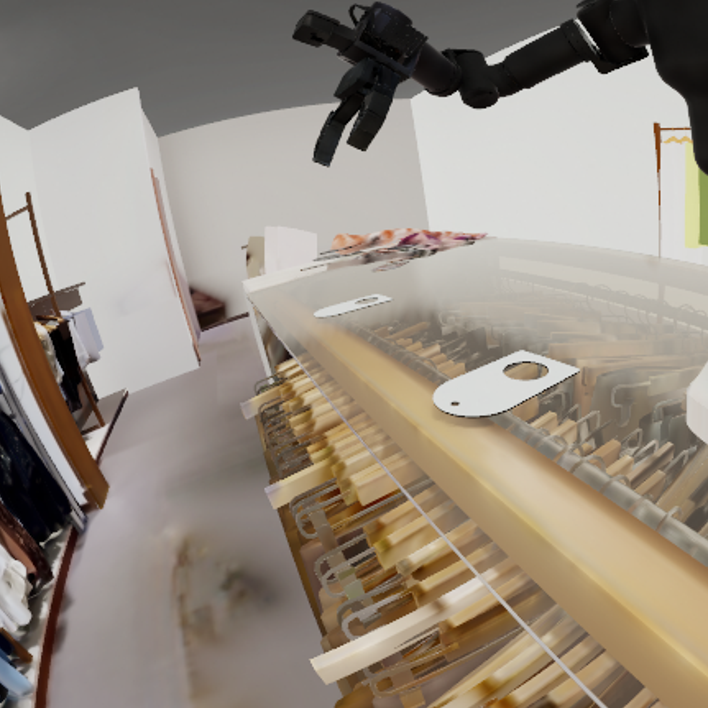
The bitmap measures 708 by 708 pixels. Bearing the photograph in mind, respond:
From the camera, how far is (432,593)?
23.3 centimetres

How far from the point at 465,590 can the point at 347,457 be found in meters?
0.204

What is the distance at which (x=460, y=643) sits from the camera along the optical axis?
0.191 m

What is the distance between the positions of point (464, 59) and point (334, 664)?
0.944 meters

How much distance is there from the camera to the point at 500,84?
0.666 metres

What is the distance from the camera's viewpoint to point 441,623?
0.667 ft

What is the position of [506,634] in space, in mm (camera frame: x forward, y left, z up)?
(208, -95, -182)

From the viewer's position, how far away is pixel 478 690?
0.503 feet

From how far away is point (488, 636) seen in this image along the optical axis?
0.198m

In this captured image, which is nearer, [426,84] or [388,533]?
[388,533]

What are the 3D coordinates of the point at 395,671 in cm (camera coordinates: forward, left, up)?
(17.9, -1.7, -17.5)

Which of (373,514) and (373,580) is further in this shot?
(373,514)

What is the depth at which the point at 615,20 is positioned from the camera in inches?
16.99

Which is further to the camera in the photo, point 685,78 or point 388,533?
point 685,78

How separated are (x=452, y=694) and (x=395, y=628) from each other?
5.9cm

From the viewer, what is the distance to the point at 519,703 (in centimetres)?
13.7

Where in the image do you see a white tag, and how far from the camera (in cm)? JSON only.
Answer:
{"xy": [482, 393], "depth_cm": 21.5}

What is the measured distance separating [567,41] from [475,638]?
0.876 m
